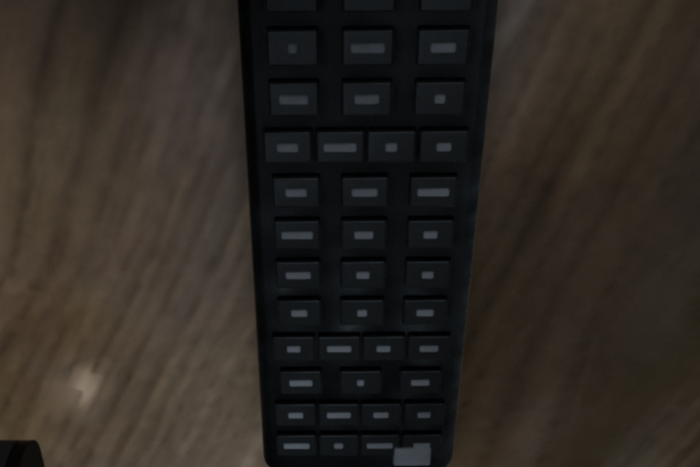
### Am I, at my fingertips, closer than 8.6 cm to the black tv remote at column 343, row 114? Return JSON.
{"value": true}

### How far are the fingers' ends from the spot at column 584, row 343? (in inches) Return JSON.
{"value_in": 4.1}

